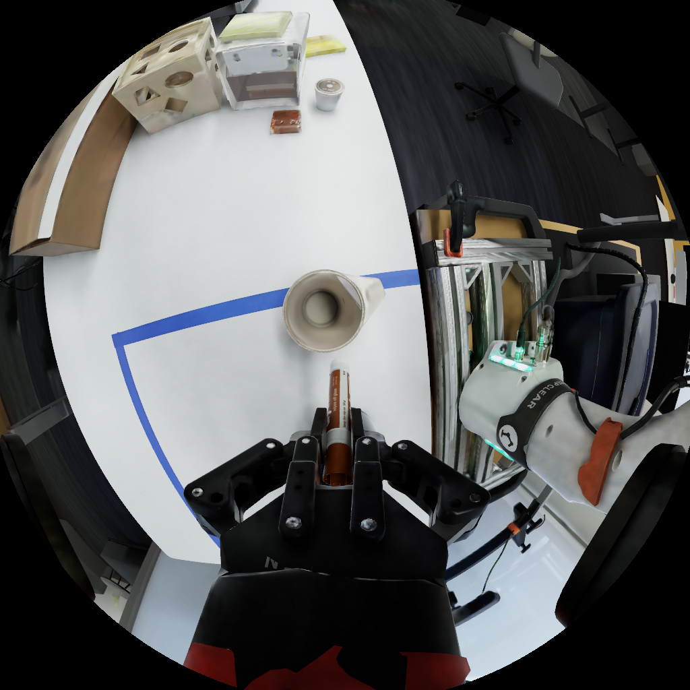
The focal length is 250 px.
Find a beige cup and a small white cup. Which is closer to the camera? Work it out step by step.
Beige cup: pixel (330, 304), depth ~ 33.7 cm
Small white cup: pixel (325, 100), depth ~ 24.5 cm
Comparison: 24.5 < 33.7
Answer: small white cup
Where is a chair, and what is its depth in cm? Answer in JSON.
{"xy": [509, 141], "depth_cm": 97.7}
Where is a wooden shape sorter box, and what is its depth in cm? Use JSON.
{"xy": [211, 98], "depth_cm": 21.0}
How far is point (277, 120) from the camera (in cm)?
25.6
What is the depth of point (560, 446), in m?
0.17
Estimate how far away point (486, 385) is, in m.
0.31
